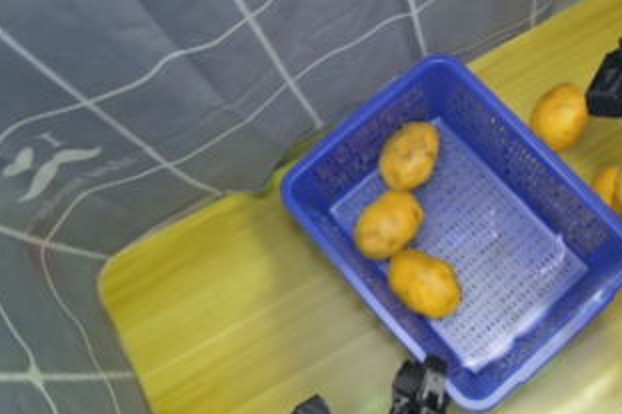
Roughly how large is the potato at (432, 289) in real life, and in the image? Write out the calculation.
True size ≈ 9.5 cm
Edges: (396, 253), (453, 310)
Apparent size = sqrt((453 - 396)^2 + (310 - 253)^2) = 81 px
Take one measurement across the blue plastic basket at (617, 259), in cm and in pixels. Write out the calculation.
True size ≈ 34.7 cm
Edges: (354, 110), (567, 343)
Apparent size = sqrt((567 - 354)^2 + (343 - 110)^2) = 316 px
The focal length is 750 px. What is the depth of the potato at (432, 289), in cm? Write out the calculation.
Distance from the camera = focal length * true size / apparent size = 750 * 9.5 / 81 = 88.0 cm
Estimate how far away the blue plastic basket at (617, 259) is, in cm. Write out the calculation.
Distance from the camera = focal length * true size / apparent size = 750 * 34.7 / 316 = 82.4 cm
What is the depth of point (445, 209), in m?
0.937
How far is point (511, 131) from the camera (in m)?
0.857
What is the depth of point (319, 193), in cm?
90.5
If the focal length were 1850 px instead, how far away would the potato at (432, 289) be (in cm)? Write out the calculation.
Distance from the camera = focal length * true size / apparent size = 1850 * 9.5 / 81 = 217.0 cm
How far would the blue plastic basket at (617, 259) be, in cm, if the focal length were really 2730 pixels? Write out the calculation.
Distance from the camera = focal length * true size / apparent size = 2730 * 34.7 / 316 = 299.8 cm
